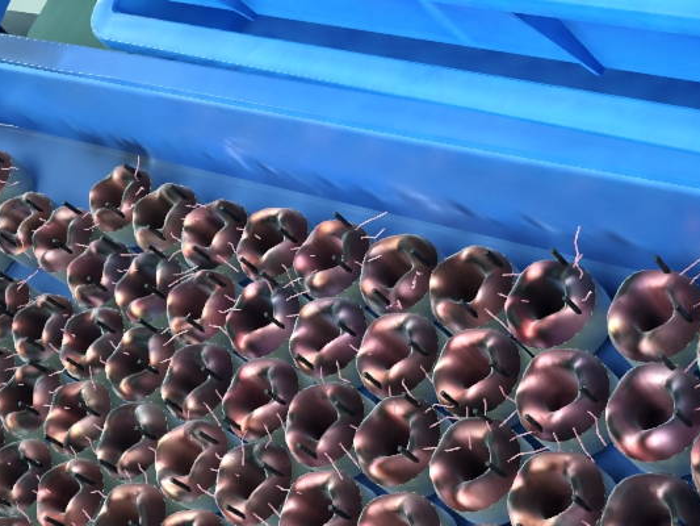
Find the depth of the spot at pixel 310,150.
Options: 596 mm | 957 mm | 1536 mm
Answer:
596 mm
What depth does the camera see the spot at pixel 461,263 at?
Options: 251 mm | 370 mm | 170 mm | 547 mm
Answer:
547 mm
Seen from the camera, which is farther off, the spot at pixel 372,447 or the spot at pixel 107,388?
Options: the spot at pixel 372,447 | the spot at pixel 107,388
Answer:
the spot at pixel 107,388
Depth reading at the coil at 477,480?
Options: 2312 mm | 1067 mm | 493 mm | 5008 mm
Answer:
493 mm
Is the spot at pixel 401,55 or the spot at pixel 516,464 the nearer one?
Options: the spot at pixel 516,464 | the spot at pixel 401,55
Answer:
the spot at pixel 516,464
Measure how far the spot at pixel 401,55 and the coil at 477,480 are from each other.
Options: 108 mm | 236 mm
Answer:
236 mm
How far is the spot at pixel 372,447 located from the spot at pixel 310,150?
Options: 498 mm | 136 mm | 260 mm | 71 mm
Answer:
136 mm
